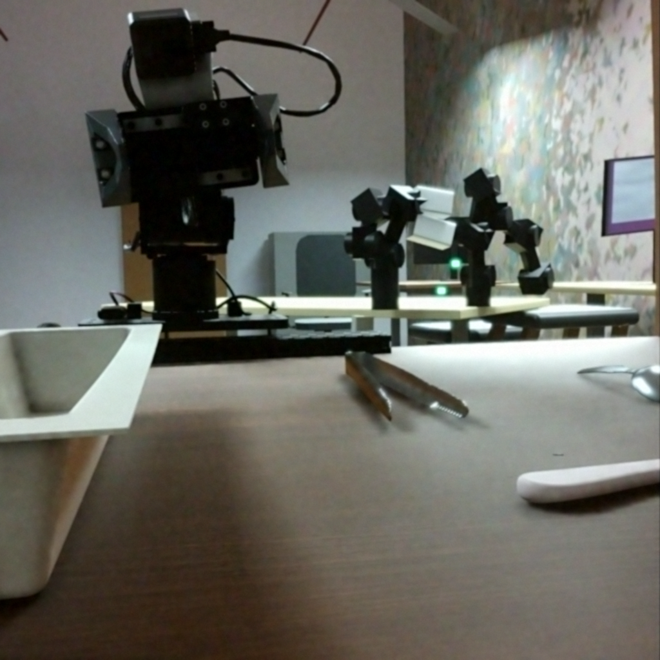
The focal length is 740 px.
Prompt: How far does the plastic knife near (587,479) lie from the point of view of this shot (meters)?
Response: The depth is 0.263 m.

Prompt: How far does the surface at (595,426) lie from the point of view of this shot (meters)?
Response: The depth is 0.390 m.

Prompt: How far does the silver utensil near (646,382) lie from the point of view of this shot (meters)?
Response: The depth is 0.462 m.

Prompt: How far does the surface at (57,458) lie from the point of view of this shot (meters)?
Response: The depth is 0.185 m.

